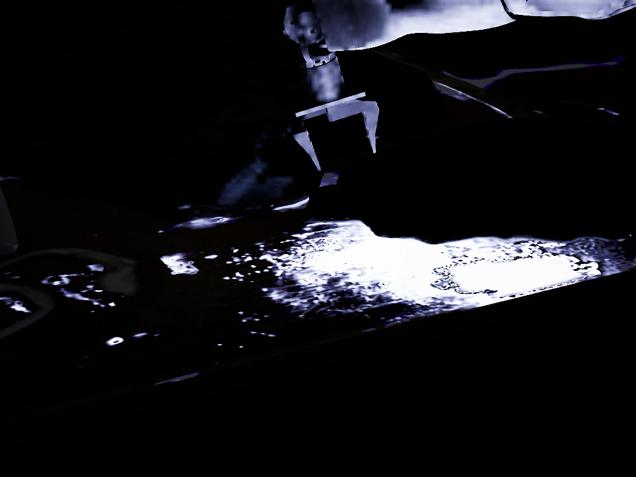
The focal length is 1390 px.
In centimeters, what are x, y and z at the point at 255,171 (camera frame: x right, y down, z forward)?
(-9.3, -10.1, 208.0)

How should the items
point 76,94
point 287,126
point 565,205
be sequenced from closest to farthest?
point 565,205
point 287,126
point 76,94

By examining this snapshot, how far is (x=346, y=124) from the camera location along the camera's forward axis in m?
2.336

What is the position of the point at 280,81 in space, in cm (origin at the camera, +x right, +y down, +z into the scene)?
(-6.1, -25.5, 225.6)

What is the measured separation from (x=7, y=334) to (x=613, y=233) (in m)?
0.827

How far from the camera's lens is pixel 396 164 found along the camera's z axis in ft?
7.139

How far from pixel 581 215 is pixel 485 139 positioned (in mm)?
371

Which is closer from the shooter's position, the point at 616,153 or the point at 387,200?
the point at 387,200

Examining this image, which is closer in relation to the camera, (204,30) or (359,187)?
(359,187)

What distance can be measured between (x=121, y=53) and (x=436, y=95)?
593mm

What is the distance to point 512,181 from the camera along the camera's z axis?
207.4cm

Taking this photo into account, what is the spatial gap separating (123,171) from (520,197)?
602 millimetres

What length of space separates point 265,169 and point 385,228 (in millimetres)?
220

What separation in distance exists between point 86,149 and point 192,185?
0.241m

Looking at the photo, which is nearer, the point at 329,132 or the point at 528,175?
the point at 528,175

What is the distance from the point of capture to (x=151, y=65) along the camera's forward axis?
95.63 inches

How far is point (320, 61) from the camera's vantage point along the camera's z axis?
76.08 inches

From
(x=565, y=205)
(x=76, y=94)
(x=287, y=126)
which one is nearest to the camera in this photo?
(x=565, y=205)

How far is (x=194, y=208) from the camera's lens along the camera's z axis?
206.1 centimetres

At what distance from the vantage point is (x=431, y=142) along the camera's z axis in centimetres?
228.2

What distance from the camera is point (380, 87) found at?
8.014ft

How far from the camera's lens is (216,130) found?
214.2 cm

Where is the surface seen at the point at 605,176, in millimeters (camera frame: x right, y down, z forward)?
(428, -92, 2074)
